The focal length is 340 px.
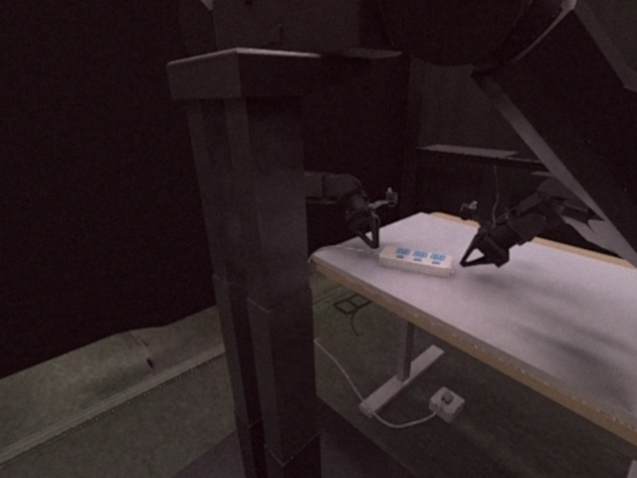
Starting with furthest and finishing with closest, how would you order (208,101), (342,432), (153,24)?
(153,24) → (342,432) → (208,101)

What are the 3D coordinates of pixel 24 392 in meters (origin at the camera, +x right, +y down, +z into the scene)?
(-1.234, 0.645, 1.414)

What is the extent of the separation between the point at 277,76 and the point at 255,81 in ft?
0.086

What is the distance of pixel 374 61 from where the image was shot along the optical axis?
70.46 inches

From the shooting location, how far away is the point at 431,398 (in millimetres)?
1279

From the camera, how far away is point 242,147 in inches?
13.74

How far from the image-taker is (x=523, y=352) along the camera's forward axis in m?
0.552

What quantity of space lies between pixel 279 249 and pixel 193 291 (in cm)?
121.7

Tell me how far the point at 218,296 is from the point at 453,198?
75.10 inches

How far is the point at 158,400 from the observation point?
1.357 meters

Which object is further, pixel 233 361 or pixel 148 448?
pixel 148 448

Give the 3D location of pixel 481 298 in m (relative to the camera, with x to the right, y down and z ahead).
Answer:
(0.337, 0.123, 0.698)

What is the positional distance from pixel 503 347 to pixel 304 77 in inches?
20.54

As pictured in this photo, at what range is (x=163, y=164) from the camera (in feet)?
4.120

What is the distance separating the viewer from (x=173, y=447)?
1.173 meters

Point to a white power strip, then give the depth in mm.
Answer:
(418, 261), 796 mm

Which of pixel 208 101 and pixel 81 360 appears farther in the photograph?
pixel 81 360

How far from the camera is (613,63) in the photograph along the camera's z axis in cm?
28.4
